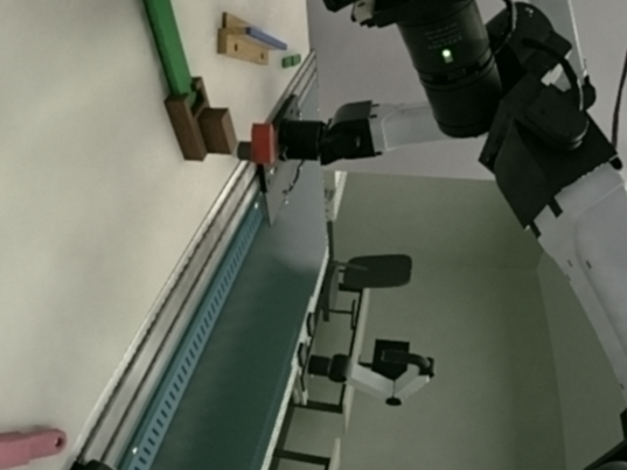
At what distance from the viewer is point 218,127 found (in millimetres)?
351

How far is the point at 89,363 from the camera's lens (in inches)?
10.58

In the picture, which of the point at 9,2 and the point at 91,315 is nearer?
the point at 9,2

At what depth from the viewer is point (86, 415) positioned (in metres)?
0.266

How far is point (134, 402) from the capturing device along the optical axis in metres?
0.336

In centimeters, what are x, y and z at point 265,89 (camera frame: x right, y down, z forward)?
(-6.7, -20.3, 57.5)

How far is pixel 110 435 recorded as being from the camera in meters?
0.299

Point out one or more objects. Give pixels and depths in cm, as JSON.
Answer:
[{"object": "pink link", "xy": [40, 446], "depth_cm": 20.6}, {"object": "stepped wooden block", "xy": [234, 33], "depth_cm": 39.7}, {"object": "brown slotted block", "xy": [207, 135], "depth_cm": 36.1}]

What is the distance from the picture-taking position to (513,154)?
0.252m

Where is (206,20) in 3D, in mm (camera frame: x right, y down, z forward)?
(-106, -207, 373)

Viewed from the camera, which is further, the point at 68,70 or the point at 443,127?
the point at 443,127

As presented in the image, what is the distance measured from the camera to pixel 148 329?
0.362 m

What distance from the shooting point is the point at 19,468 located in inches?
7.74

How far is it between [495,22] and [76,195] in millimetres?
320

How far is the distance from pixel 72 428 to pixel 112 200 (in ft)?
0.552

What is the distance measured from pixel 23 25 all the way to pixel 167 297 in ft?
0.909

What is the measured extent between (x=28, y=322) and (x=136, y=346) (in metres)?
0.131

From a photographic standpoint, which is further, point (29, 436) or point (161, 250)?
point (161, 250)
